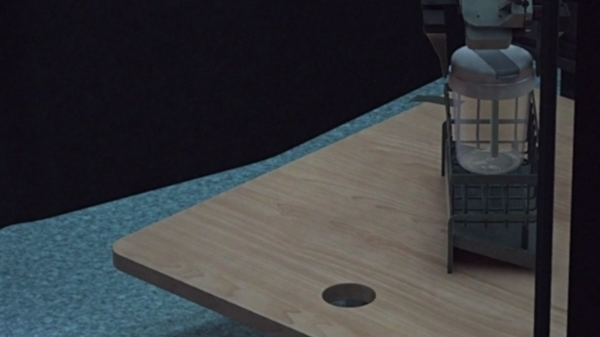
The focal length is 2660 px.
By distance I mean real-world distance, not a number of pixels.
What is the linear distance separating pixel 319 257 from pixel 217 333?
1.169 metres

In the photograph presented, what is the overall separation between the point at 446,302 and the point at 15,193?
1275 millimetres

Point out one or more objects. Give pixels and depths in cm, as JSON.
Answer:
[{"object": "translucent lidded container", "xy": [483, 152], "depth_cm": 261.2}]

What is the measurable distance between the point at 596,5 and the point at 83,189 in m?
2.565

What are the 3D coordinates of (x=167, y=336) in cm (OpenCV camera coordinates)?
(-18.5, 23.5, 371.5)

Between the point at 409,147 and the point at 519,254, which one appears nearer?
the point at 519,254

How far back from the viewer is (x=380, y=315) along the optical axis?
245.8 cm

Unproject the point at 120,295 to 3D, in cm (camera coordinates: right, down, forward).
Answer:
(-25.8, 18.3, 383.1)

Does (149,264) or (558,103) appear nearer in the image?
(149,264)

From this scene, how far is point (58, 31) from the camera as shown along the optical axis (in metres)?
3.584

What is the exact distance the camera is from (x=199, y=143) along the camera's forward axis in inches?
148.26

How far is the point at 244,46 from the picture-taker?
12.318 ft

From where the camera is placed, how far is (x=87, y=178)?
3681mm

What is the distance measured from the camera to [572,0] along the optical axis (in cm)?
295.9

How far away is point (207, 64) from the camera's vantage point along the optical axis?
3.733m

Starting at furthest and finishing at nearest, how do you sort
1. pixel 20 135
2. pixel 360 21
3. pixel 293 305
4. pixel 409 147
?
pixel 360 21
pixel 20 135
pixel 409 147
pixel 293 305

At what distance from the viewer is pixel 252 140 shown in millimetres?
3814

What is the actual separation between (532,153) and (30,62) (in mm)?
1132
